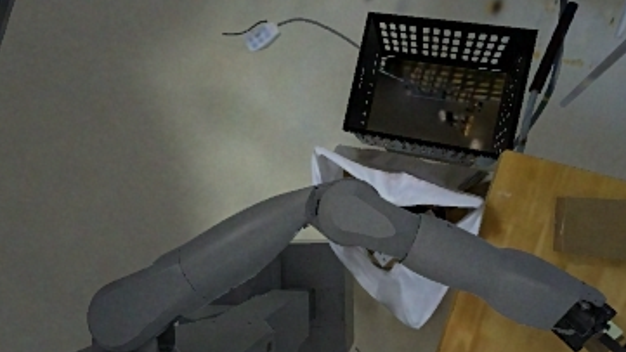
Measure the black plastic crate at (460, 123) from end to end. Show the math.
Physical span ≈ 47.9 cm
Endpoints: (355, 68), (523, 100)
Span in the image = sqrt((523 - 355)^2 + (100 - 68)^2) = 171 px
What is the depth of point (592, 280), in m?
0.85
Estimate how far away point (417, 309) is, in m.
1.08
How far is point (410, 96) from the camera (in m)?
1.33
